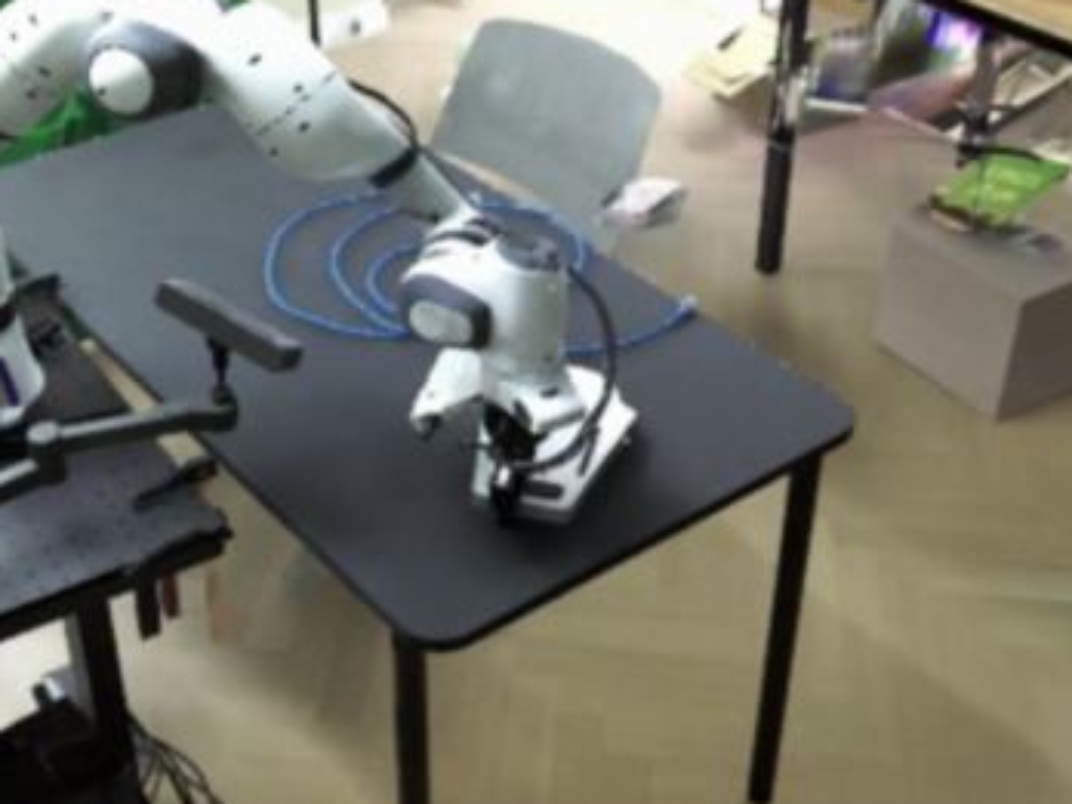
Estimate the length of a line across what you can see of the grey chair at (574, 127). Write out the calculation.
Actual size ≈ 29.6 cm
Edge pixels: (535, 193), (621, 52)
Size in pixels = √((621 - 535)² + (193 - 52)²) = 165 px
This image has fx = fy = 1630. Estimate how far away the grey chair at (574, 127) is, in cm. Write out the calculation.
Distance from the camera = focal length · actual size / size in pixels = 1630 · 29.6 / 165 = 292.4 cm
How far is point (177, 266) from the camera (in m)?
2.390
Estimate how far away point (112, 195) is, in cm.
257.2
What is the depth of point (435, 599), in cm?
179.4
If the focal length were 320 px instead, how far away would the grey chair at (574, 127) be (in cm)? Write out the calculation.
Distance from the camera = focal length · actual size / size in pixels = 320 · 29.6 / 165 = 57.4 cm
